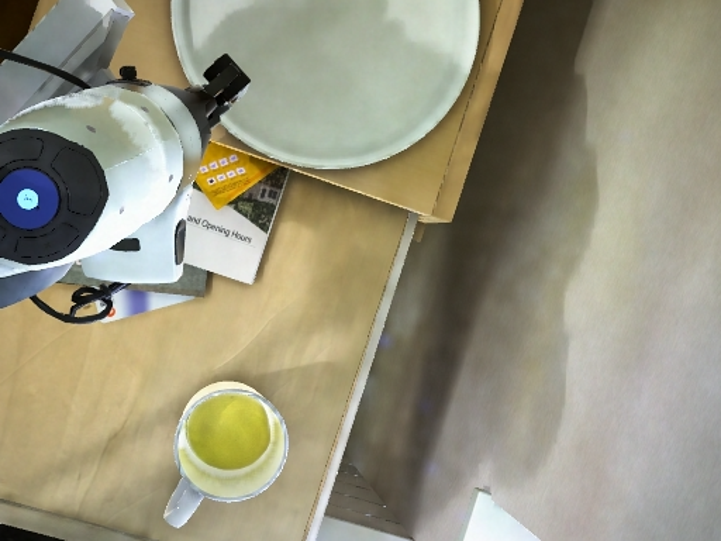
Q: Looking at this photo, is pixel column 223, row 245 farther from the camera than pixel column 433, row 250? Reply YES or NO.
A: NO
Q: Find the real distance, not the image one, between pixel column 223, row 245 and pixel column 385, row 130. Measure in centimeters. Just the number.
A: 17.6
Q: How far into the scene is pixel column 594, row 3, counting from the camera? Measure in centimeters. Just the number.
A: 108.1
Q: Range to pixel column 697, row 266? Measure in centimeters. Just the number.
A: 70.5
Q: What depth would a depth sensor at the camera report for pixel column 385, row 130? Measure in centimeters. Just the number.
A: 94.2
Q: Estimate how far from the lens pixel column 531, row 300 is. Measure in centimeters. Just the number.
A: 98.7
Q: Pixel column 594, row 3 from pixel column 531, row 300, distance? Measure in centimeters. Just the number.
A: 32.0
Q: Quick check: how far is pixel column 607, row 150 from pixel column 433, row 250? Measure in centimeters. Just the number.
A: 50.1
